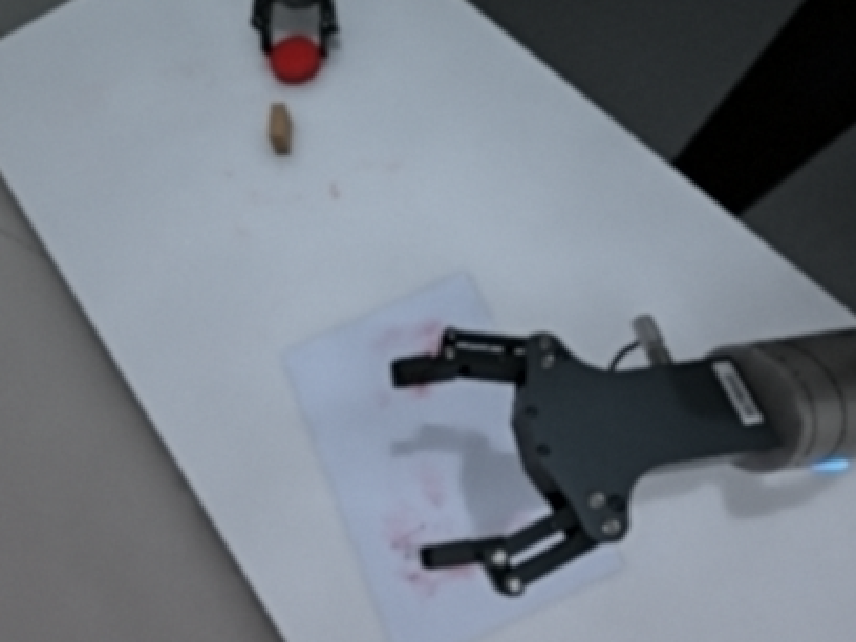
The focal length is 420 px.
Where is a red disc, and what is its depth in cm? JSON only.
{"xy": [296, 51], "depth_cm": 50.6}
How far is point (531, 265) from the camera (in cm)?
42.7
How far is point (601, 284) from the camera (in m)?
0.417
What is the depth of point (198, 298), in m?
0.442
